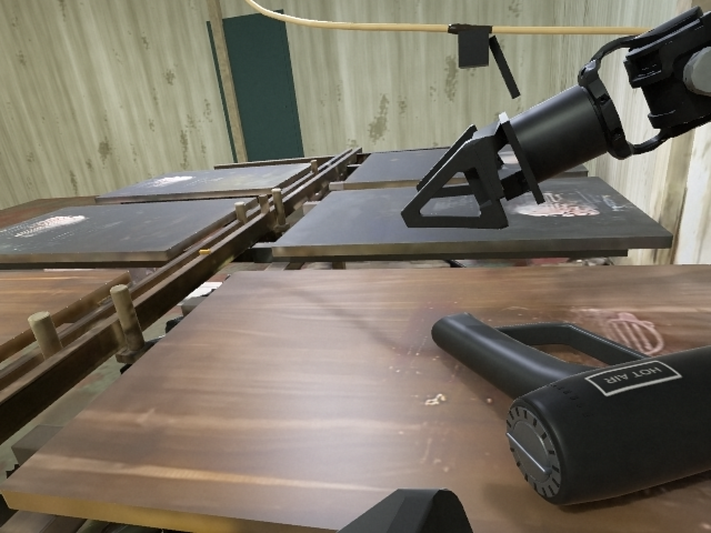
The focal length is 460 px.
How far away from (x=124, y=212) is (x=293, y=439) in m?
1.05

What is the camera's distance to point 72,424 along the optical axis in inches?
15.60

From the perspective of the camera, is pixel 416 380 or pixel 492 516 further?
pixel 416 380

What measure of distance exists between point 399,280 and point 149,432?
34.2 cm

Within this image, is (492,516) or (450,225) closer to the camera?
(492,516)

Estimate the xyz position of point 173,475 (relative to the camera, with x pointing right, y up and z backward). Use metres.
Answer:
(-0.131, -0.151, -0.331)

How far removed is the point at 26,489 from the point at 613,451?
39.2 cm

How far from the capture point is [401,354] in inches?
17.45

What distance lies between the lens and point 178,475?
1.083ft

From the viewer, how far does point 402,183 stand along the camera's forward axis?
1223mm

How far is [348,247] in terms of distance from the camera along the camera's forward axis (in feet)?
2.50

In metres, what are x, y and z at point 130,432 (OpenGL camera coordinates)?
(-0.186, -0.137, -0.379)

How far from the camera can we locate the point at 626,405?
0.26 meters

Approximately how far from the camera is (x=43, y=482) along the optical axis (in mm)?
338

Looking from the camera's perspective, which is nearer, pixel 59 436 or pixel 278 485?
pixel 278 485

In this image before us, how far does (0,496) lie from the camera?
85.3 cm

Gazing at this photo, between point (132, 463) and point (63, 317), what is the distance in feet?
1.25
